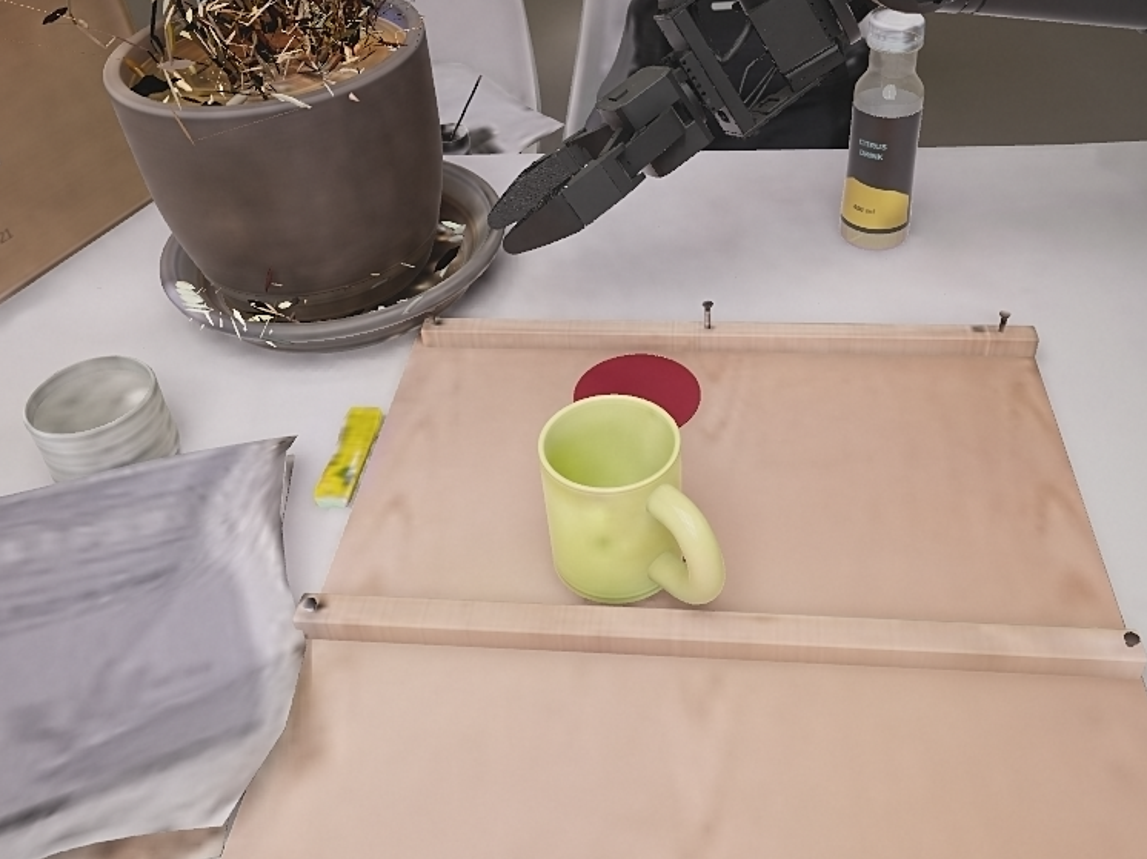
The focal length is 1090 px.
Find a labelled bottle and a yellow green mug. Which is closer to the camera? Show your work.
Labelled bottle: at (887, 139), depth ≈ 84.9 cm
Yellow green mug: at (592, 492), depth ≈ 57.0 cm
Depths: 57.0 < 84.9
Answer: yellow green mug
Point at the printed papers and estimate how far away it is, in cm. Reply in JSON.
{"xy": [116, 727], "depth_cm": 57.8}
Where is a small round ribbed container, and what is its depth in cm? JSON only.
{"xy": [126, 407], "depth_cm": 72.1}
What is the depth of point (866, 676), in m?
0.586
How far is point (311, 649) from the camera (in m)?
0.615
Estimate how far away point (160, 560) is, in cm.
65.2
